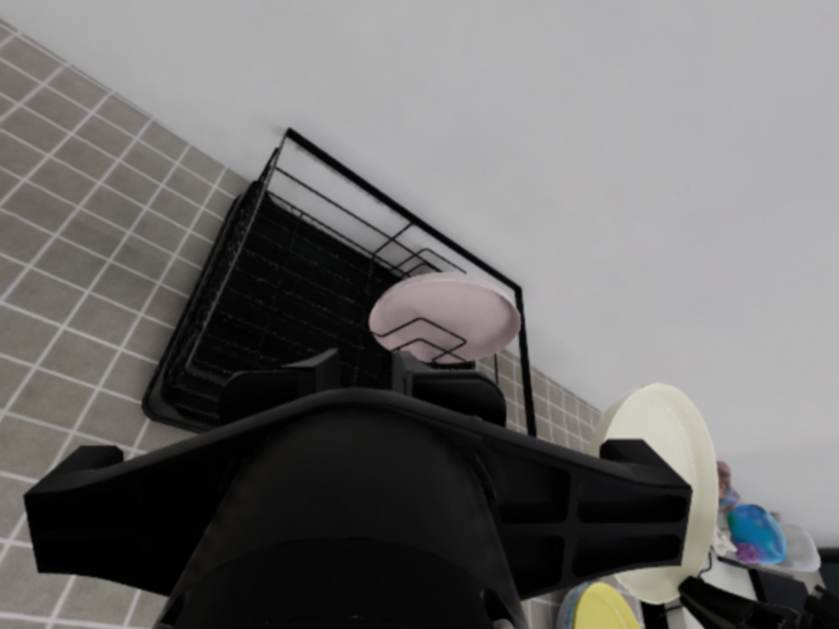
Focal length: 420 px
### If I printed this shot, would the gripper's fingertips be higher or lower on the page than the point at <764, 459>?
Higher.

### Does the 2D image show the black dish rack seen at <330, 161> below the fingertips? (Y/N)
N.

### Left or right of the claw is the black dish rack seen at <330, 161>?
Left.

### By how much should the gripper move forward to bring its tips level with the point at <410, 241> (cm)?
44.0 cm.

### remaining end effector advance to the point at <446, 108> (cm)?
30.8 cm.

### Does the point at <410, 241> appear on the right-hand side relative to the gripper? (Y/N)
Y.

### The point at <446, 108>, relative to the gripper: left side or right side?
Right.

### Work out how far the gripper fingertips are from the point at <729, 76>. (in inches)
17.4 in.

